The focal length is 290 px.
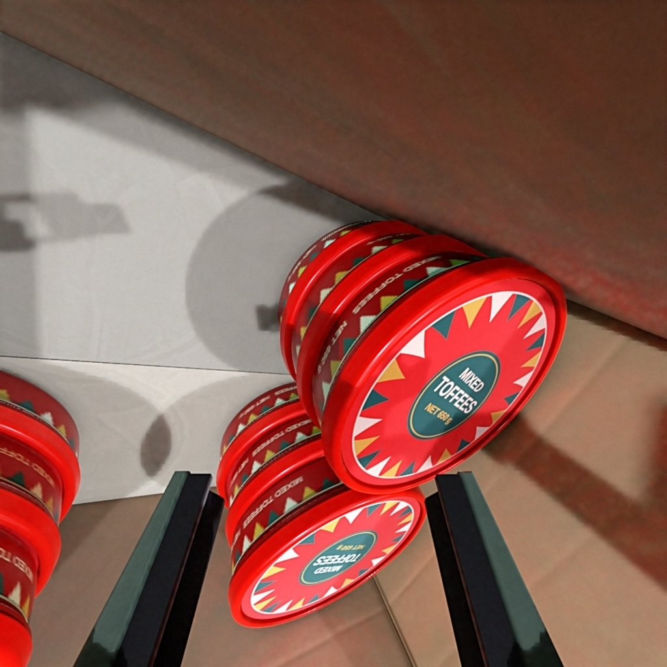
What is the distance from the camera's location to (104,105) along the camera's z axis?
21.3cm

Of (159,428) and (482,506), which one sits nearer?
(482,506)

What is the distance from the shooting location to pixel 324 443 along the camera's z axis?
0.22 meters

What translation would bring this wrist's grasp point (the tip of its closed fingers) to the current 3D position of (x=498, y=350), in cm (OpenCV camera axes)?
(14.0, -3.2, 13.0)

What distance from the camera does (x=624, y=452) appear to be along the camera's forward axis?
0.25 metres

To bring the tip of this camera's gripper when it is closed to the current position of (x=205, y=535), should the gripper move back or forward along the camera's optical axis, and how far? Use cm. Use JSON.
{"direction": "back", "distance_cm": 1.7}

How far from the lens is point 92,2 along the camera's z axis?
0.07 meters

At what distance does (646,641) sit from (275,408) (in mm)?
381

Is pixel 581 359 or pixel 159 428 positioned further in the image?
pixel 159 428

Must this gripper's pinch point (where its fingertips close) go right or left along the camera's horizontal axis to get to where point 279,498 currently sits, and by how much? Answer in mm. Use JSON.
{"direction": "left", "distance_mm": 50}

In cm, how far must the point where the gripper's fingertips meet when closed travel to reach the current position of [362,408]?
9.5

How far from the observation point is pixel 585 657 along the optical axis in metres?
0.26

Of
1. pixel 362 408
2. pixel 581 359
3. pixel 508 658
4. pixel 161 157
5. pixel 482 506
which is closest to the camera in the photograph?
pixel 508 658

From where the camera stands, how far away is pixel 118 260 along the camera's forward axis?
26.5 centimetres

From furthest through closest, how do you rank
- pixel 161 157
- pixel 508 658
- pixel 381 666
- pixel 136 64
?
pixel 381 666
pixel 161 157
pixel 136 64
pixel 508 658

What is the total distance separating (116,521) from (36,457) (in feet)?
0.67

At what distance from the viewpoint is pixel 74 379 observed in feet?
0.99

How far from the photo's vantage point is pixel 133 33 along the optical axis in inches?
3.06

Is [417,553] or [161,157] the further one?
[417,553]

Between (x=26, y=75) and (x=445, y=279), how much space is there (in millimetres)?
303

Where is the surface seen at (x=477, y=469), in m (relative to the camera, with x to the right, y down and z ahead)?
(0.174, 0.165, 0.354)

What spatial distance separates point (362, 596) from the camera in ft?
1.41

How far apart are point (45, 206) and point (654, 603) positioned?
22.25 inches

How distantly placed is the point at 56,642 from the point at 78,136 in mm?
461

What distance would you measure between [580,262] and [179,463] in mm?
494

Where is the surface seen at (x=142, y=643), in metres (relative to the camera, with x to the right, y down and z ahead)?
(-0.043, 0.070, 0.066)

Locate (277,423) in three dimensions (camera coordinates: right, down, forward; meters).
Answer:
(-0.069, 0.110, 0.359)
